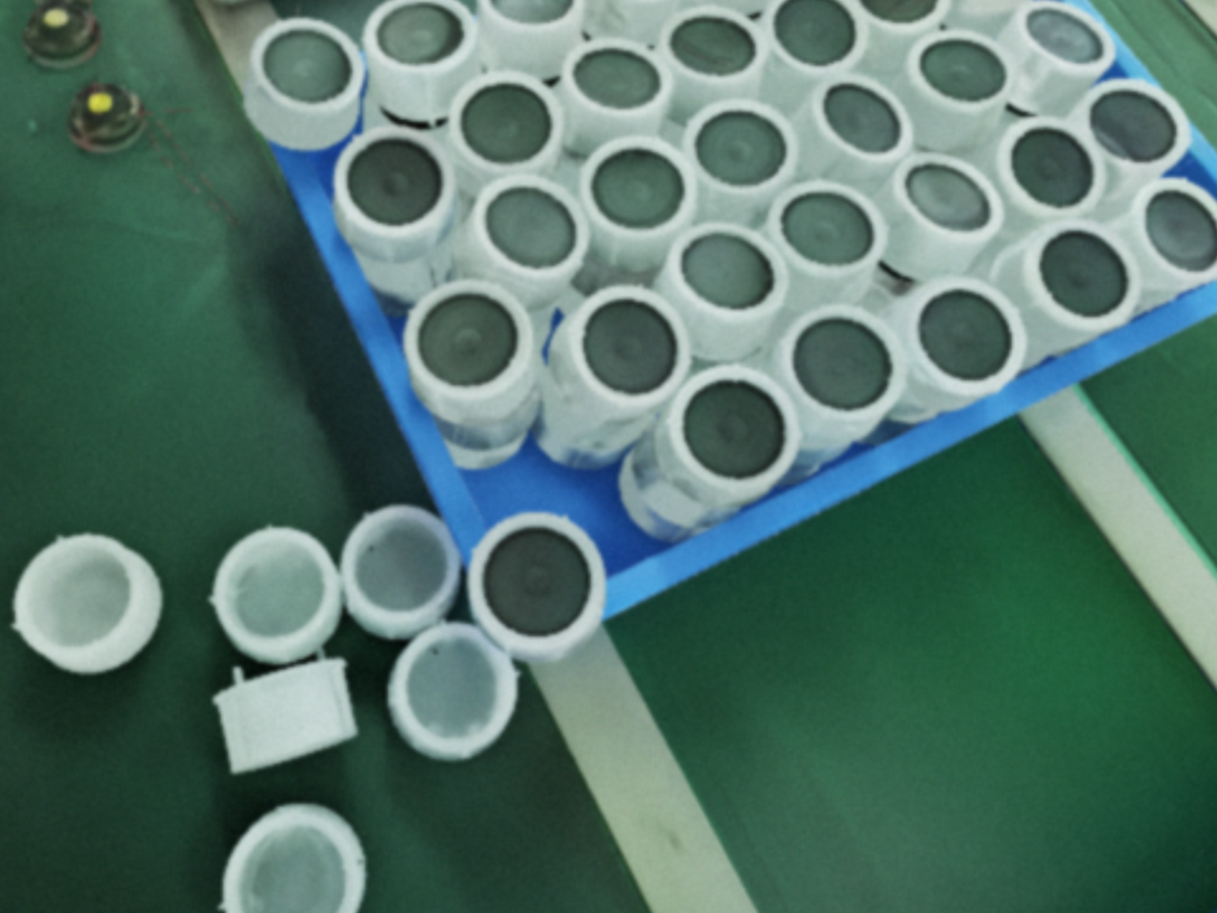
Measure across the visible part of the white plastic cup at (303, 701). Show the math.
Real size ≈ 6.1 cm
Endpoints: (223, 724), (347, 690)
Size in pixels = √((347 − 223)² + (724 − 690)²) = 129 px
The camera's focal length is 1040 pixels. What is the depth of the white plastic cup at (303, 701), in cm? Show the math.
Depth = focal length × real size ÷ size in pixels = 1040 × 6.1 ÷ 129 = 49.2 cm
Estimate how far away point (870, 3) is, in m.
0.63
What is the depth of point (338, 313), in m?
0.65
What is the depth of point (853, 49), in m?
0.60
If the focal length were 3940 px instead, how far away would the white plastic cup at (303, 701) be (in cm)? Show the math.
Depth = focal length × real size ÷ size in pixels = 3940 × 6.1 ÷ 129 = 186.3 cm
